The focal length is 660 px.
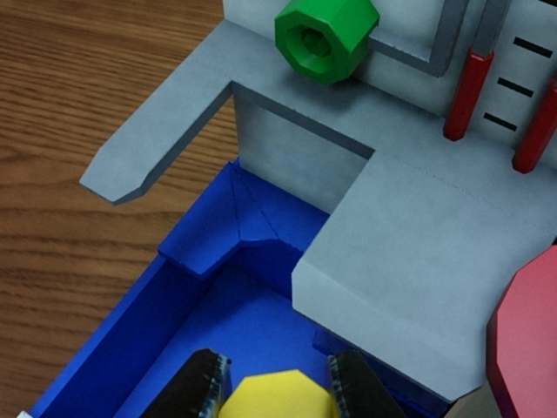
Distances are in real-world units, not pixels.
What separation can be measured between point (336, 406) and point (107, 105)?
294mm

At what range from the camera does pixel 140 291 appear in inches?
8.81

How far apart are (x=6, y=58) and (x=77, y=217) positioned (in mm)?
116

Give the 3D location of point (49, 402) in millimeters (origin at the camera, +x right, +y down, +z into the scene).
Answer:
(-71, 60, 205)

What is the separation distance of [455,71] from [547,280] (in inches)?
2.02

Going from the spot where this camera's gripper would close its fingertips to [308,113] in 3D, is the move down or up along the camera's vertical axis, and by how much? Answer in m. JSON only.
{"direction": "up", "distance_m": 0.051}

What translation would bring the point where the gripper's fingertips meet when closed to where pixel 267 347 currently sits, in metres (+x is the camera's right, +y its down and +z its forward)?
(-0.005, 0.029, 0.171)

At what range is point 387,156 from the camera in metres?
0.159

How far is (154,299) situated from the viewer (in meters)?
0.237

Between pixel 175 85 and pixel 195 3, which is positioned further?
pixel 195 3

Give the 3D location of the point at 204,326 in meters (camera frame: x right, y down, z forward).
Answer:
(-0.031, 0.049, 0.275)

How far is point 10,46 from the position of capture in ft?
1.207

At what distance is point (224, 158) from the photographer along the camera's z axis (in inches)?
12.85

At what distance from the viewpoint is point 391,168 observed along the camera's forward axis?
0.514 feet

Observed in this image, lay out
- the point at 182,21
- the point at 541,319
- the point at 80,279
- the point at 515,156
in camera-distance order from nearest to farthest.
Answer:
the point at 541,319, the point at 515,156, the point at 80,279, the point at 182,21

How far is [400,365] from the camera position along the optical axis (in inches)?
5.33

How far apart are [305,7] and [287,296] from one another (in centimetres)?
15.7

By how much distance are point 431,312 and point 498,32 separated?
58mm

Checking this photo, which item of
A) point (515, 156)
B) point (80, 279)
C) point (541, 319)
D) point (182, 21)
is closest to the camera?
point (541, 319)

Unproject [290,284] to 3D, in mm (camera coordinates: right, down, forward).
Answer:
(5, 30, 267)

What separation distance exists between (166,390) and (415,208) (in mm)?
84

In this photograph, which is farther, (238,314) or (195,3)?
(195,3)

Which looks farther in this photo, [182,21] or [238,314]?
[182,21]

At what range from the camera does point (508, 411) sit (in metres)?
0.122

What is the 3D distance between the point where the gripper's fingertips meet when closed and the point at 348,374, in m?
0.016

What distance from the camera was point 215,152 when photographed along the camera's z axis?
0.328 metres

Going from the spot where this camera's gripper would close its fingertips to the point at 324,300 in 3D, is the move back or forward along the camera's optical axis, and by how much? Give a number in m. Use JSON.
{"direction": "forward", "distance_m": 0.043}
